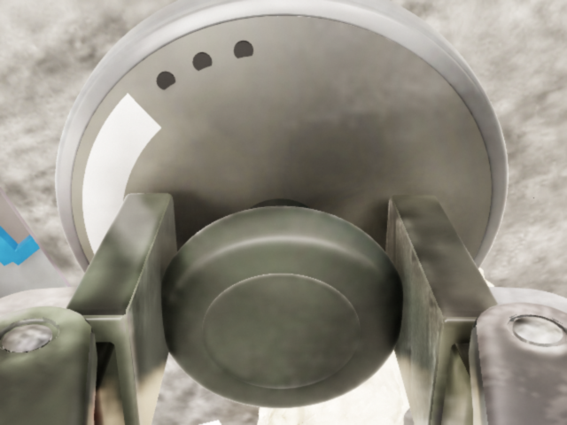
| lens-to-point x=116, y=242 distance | 3.5 in |
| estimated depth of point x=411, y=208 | 3.9 in |
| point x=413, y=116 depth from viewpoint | 4.0 in |
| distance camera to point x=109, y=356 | 2.8 in |
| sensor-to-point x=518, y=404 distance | 2.1 in |
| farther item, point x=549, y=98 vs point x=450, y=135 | point x=549, y=98 |
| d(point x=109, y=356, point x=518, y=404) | 1.6 in |
